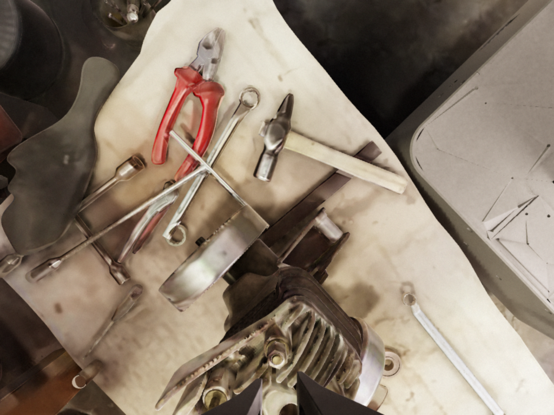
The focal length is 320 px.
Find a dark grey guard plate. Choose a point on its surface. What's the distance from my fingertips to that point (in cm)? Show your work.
Where the fingertips would meet: pixel (279, 388), depth ≈ 15.5 cm
Dark grey guard plate: pixel (55, 175), depth ≈ 36.5 cm
Forward = object depth - fingertip depth = 36.5 - 15.5 = 21.0 cm
Right of the fingertips ≈ -25.7 cm
Down from the fingertips ≈ -12.6 cm
Distance = sqrt(forward^2 + right^2 + down^2) = sqrt(21.0^2 + (-25.7)^2 + (-12.6)^2) = 35.5 cm
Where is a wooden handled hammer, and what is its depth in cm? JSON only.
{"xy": [264, 171], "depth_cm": 36.9}
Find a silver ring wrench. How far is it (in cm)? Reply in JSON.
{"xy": [221, 142], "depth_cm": 37.7}
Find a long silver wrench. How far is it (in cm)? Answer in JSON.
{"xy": [460, 366], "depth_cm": 38.7}
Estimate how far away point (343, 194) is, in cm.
39.3
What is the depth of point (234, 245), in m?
0.283
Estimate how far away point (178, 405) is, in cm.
19.5
